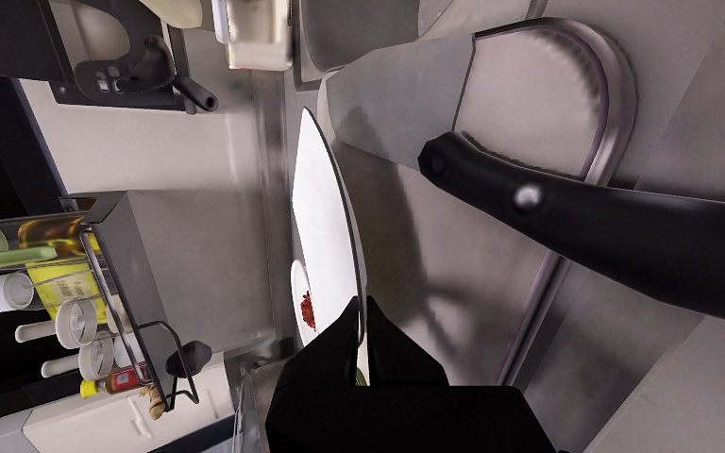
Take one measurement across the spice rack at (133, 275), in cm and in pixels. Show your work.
True span ≈ 41.2 cm
Opposite edges: (98, 191), (189, 399)
Span in pixels = √((189 - 98)² + (399 - 191)²) = 227 px
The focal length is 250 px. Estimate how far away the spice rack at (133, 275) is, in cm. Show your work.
Distance = focal length × true span / span in pixels = 250 × 41.2 / 227 = 45.4 cm
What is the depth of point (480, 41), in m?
0.105
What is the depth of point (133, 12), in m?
0.327
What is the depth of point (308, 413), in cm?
6.6
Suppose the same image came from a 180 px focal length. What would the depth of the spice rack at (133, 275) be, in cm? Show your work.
Distance = focal length × true span / span in pixels = 180 × 41.2 / 227 = 32.7 cm
